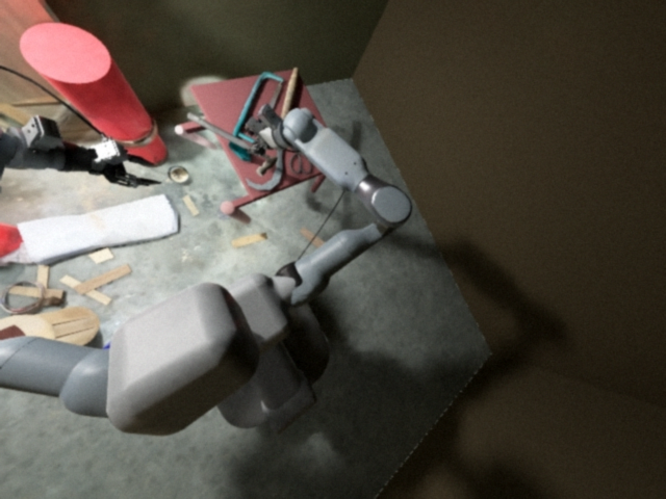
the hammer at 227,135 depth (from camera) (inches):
29.8
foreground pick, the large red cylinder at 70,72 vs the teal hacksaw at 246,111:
large red cylinder
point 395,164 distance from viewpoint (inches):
70.0
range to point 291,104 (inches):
39.6
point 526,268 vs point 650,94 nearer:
point 650,94
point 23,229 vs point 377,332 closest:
point 23,229
